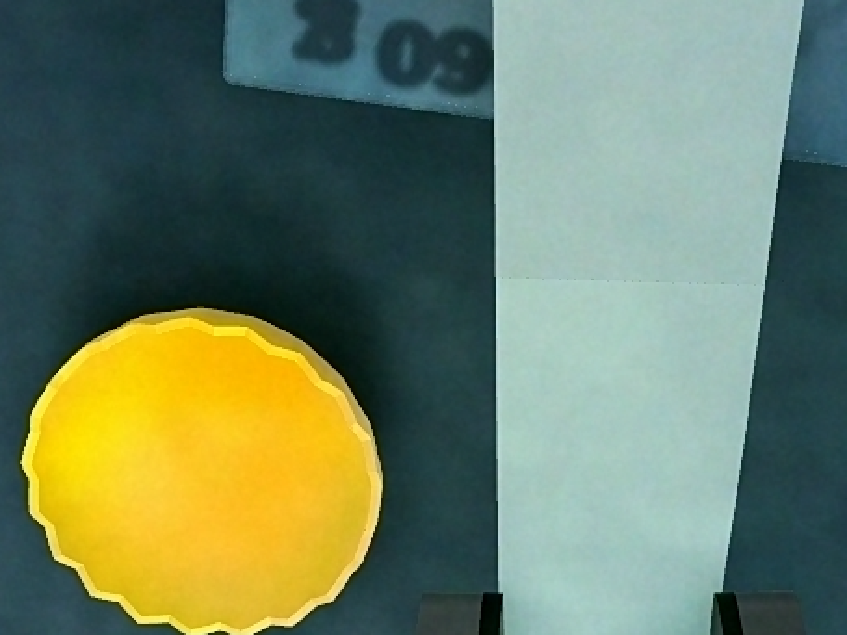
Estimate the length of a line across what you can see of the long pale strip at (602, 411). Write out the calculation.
Actual span ≈ 1.9 cm
Edge pixels: (496, 410), (748, 414)
Apparent span = √((748 - 496)² + (414 - 410)²) = 252 px
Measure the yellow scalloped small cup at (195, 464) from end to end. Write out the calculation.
Actual span ≈ 4.7 cm
Edge pixels: (80, 349), (332, 601)
Apparent span = √((332 - 80)² + (601 - 349)²) = 356 px
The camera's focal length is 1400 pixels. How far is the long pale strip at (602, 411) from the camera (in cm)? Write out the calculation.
Depth = focal length × actual span / apparent span = 1400 × 1.9 / 252 = 10.6 cm
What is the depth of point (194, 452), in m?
0.207
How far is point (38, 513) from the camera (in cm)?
18.6
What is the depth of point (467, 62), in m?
0.116
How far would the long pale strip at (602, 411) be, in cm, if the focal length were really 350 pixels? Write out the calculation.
Depth = focal length × actual span / apparent span = 350 × 1.9 / 252 = 2.6 cm
